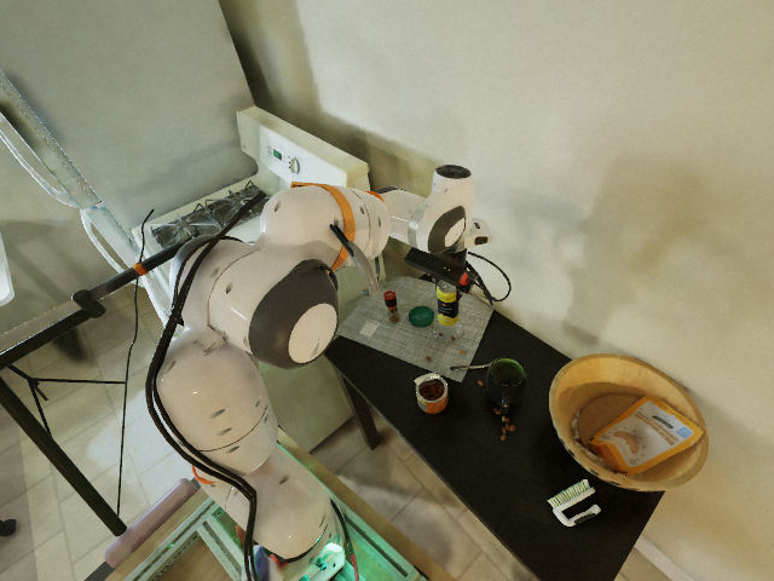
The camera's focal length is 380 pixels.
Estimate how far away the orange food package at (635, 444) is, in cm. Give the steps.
Physical size ≈ 19.6 cm
Edge pixels: (610, 465), (678, 412)
Size in the image = √((678 − 610)² + (465 − 412)²) = 86 px
Distance from the camera = focal length × physical size / size in the image = 380 × 19.6 / 86 = 86.6 cm
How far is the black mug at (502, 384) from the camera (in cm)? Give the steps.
Physical size ≈ 11.8 cm
Edge pixels: (491, 397), (521, 364)
Size in the image = √((521 − 491)² + (397 − 364)²) = 45 px
Distance from the camera = focal length × physical size / size in the image = 380 × 11.8 / 45 = 99.6 cm
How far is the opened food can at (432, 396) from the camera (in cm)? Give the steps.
Physical size ≈ 10.1 cm
Edge pixels: (429, 374), (435, 412)
Size in the image = √((435 − 429)² + (412 − 374)²) = 38 px
Distance from the camera = focal length × physical size / size in the image = 380 × 10.1 / 38 = 101.0 cm
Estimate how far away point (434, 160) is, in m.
1.113
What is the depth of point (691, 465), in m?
0.758
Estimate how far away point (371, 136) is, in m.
1.294
